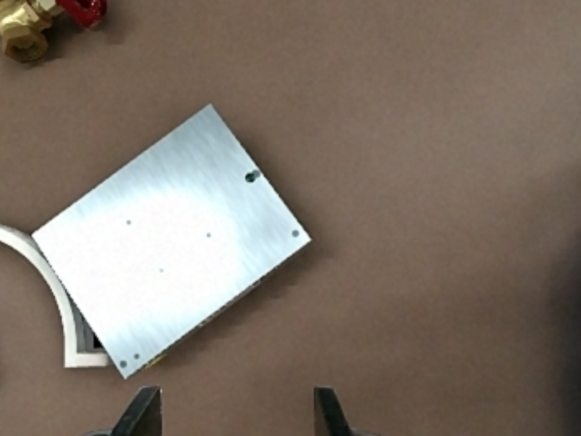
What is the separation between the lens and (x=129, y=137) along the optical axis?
0.266 meters

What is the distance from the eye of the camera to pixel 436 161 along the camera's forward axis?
0.279 meters

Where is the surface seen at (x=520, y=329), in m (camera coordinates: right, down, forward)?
(0.138, 0.075, 0.258)

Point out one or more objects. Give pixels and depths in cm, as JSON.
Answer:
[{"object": "brass valve", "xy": [27, 47], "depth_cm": 26.8}, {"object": "silver metal box", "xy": [109, 248], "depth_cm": 21.0}]

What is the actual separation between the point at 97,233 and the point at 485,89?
0.265m

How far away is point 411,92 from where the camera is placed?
288 mm

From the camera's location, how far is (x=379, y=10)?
0.299 m

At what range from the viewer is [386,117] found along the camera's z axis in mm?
283

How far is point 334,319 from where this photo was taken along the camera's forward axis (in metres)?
0.250

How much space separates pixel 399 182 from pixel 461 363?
12.0cm

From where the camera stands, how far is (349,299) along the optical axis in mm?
254

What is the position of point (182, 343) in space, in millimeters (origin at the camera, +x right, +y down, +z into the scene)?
(-73, 85, 238)

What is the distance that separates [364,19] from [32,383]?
33.1 centimetres

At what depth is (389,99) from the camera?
0.286 m
